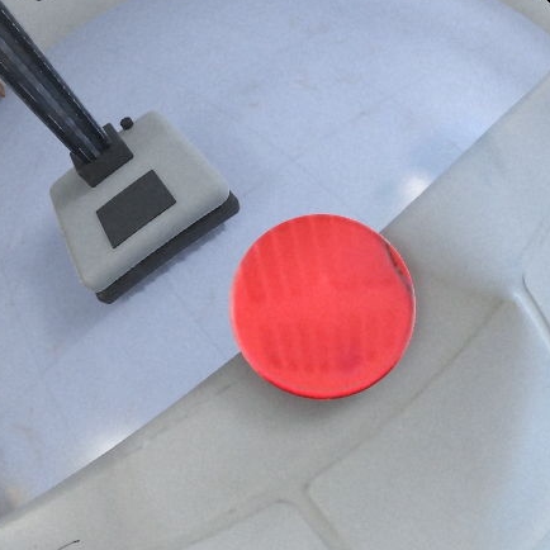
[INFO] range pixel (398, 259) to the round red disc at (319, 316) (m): 0.027
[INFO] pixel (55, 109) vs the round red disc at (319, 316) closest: round red disc at (319, 316)
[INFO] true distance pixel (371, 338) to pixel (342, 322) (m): 0.009
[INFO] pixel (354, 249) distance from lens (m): 0.082
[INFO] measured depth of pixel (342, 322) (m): 0.076
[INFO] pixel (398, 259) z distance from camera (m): 0.080
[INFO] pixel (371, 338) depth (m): 0.074
